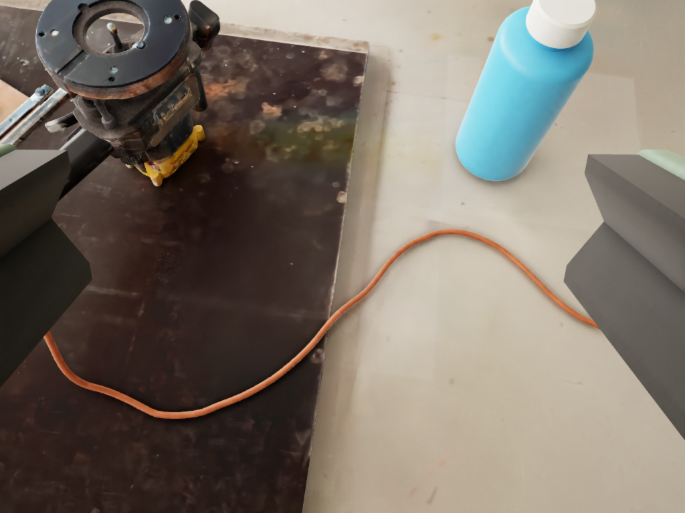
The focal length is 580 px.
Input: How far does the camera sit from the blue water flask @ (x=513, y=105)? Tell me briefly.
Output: 692 millimetres, roughly.
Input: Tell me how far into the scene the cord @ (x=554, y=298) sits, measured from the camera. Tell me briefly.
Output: Depth: 782 millimetres.
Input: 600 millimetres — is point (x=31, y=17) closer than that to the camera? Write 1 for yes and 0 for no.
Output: 0
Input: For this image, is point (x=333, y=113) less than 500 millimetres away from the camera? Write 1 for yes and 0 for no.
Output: 0
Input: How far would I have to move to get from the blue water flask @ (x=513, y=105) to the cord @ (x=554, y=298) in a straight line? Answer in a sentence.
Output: I get 267 millimetres.
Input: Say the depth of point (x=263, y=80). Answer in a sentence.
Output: I'd say 877 millimetres.
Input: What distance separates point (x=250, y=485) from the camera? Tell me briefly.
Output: Roughly 661 millimetres from the viewpoint.
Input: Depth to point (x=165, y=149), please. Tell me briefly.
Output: 738 millimetres, roughly.
